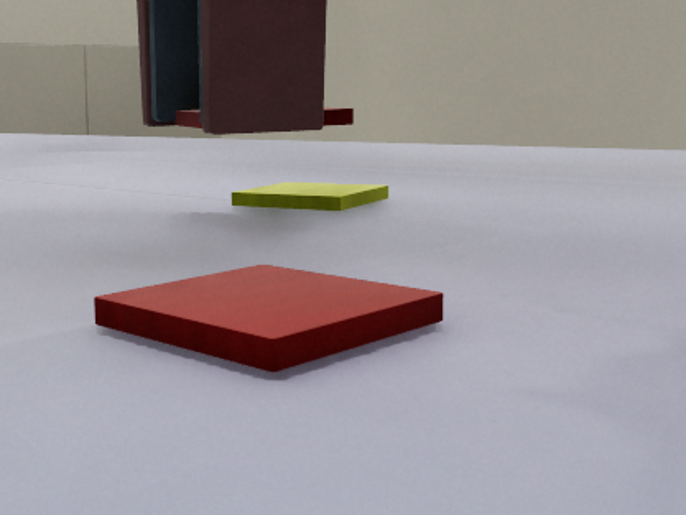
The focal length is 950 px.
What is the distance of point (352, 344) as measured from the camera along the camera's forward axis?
90 mm

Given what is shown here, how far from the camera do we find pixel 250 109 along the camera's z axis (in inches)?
6.18

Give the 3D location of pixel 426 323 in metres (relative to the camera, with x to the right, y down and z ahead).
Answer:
(0.008, 0.006, 0.099)

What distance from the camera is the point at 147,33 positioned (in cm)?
18.1

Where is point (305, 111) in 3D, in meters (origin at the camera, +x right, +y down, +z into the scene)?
(-0.007, -0.025, 0.162)

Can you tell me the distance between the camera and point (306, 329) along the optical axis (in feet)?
0.277

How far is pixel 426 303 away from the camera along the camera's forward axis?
9.8 centimetres

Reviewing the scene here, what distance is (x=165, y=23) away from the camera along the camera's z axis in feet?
0.587

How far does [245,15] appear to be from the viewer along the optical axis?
153 millimetres

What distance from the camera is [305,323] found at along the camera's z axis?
0.087 meters

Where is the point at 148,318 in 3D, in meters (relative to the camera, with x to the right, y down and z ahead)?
(-0.019, 0.006, 0.091)

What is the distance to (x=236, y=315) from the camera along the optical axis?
0.090 meters

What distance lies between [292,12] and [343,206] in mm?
49
